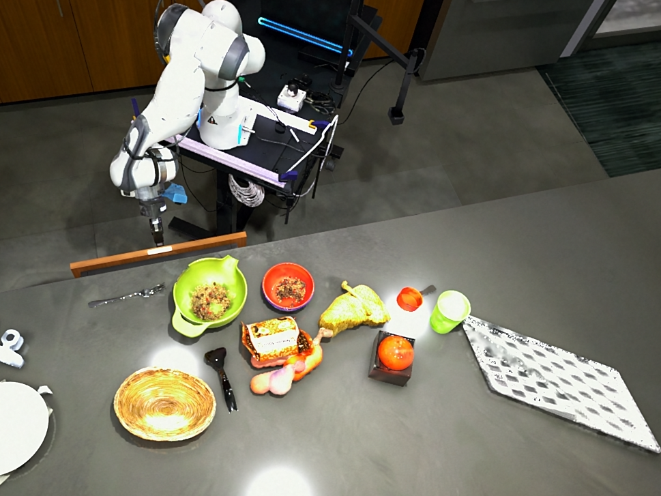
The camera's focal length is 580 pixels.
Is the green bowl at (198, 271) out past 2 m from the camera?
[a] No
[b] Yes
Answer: a
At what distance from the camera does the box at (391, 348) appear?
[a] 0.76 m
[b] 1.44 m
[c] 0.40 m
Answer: b
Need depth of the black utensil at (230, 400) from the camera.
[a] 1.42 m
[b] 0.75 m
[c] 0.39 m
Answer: a
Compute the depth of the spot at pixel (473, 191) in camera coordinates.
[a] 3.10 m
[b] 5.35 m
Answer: a
